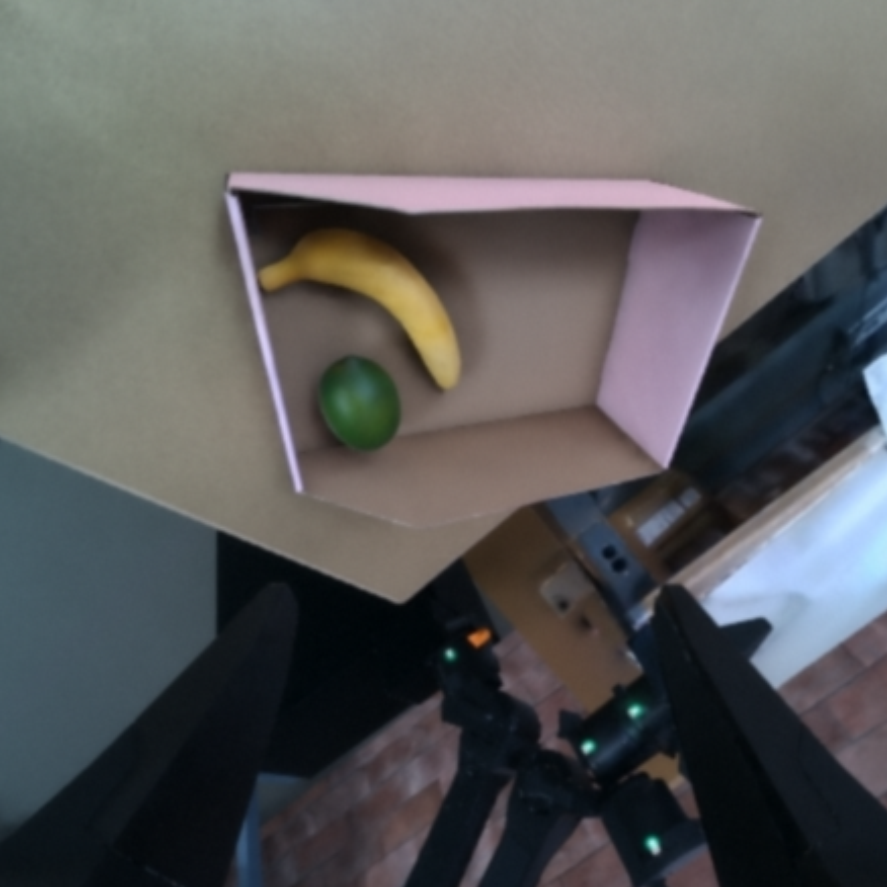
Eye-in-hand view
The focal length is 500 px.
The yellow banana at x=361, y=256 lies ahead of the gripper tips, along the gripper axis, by 0.26 meters.
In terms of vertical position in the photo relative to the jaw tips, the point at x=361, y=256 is further up.
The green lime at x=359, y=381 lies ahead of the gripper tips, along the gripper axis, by 0.24 meters.
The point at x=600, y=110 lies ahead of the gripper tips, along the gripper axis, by 0.37 meters.
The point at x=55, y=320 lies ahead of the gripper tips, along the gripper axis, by 0.22 meters.
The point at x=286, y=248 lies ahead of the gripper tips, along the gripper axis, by 0.28 meters.
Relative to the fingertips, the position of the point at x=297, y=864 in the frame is lower.
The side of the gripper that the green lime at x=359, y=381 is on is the left.
